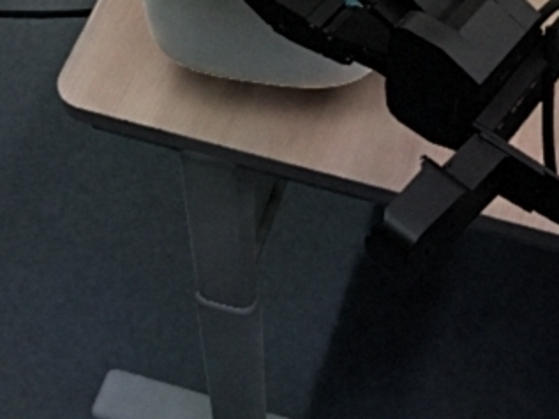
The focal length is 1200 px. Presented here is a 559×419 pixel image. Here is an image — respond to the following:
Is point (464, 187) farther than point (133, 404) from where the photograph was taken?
No

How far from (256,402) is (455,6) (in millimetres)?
774

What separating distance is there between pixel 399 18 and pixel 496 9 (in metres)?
0.052

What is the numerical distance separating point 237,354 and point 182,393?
278 mm

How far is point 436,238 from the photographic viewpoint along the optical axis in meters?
0.569

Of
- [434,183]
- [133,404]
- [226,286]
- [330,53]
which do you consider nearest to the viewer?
[434,183]

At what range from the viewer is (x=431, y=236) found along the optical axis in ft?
1.841

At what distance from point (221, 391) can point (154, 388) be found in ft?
0.611

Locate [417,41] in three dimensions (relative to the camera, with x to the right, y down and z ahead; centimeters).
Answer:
(6.6, -8.1, 57.4)

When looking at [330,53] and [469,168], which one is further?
[330,53]

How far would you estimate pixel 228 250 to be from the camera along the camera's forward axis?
3.324ft

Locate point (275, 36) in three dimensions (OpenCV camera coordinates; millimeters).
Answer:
(-2, -113, 784)

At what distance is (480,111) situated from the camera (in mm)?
584

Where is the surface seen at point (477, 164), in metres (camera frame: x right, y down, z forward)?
(0.095, -0.022, 0.572)

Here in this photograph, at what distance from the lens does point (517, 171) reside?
0.579 m

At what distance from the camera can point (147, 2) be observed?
811 millimetres

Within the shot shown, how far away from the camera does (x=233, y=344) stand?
3.826 ft

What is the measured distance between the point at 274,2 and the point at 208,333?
55.2 cm

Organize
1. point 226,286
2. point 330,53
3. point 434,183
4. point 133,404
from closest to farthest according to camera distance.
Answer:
point 434,183 < point 330,53 < point 226,286 < point 133,404

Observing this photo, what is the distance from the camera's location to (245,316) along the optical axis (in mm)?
1108

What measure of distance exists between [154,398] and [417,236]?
0.939m

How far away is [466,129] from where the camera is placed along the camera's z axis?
0.601 meters
